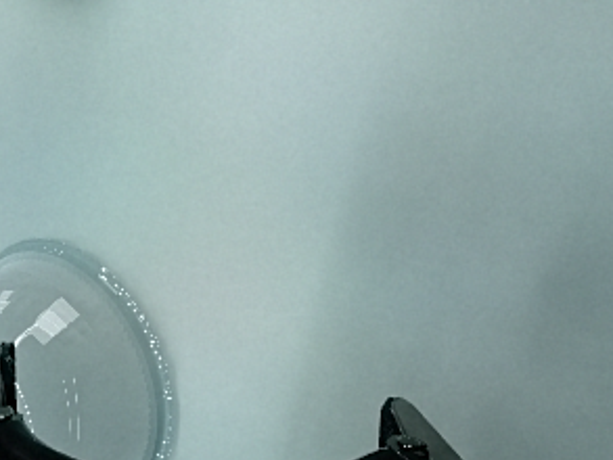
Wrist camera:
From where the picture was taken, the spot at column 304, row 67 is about 23.0cm away.
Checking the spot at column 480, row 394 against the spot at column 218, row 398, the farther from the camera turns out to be the spot at column 218, row 398.
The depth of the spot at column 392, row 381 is 24.8cm.
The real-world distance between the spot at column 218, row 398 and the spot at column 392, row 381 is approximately 8.9cm.
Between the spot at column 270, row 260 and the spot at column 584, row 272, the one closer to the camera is the spot at column 584, row 272.
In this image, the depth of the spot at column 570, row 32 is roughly 20.0cm.
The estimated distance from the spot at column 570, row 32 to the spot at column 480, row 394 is 13.3cm.
